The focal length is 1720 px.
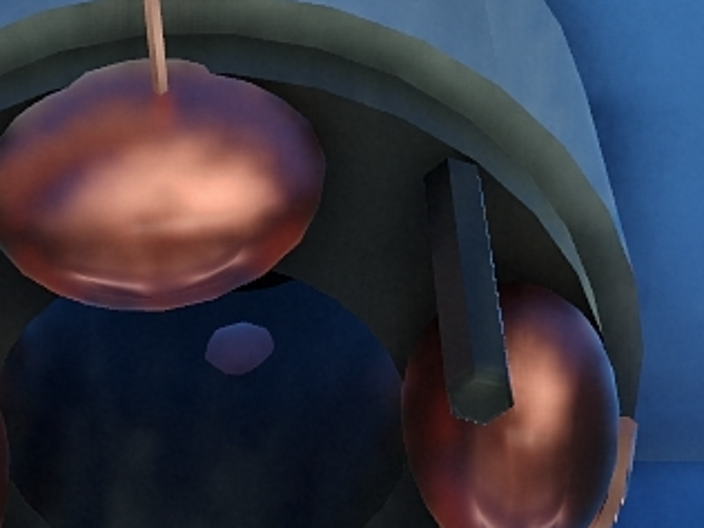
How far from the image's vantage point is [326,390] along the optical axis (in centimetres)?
8.2

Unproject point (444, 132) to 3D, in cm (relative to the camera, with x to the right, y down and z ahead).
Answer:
(0.3, -0.5, 6.2)

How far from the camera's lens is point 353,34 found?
6.2cm

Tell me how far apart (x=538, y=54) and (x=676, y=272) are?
0.025 meters

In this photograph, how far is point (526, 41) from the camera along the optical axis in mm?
71

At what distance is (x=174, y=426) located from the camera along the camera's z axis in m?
0.082

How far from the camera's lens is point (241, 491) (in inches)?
3.07

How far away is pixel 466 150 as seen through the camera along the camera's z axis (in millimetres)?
62

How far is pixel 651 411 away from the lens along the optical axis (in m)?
0.097

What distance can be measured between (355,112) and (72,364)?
0.084 ft

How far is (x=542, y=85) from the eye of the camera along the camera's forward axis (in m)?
0.068

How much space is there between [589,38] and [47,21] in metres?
0.032

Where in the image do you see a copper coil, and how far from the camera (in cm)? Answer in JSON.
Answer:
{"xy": [212, 50], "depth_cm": 6.1}

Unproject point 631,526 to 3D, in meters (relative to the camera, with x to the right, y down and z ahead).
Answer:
(0.015, 0.014, 0.096)

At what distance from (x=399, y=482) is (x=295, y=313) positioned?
2.0 centimetres
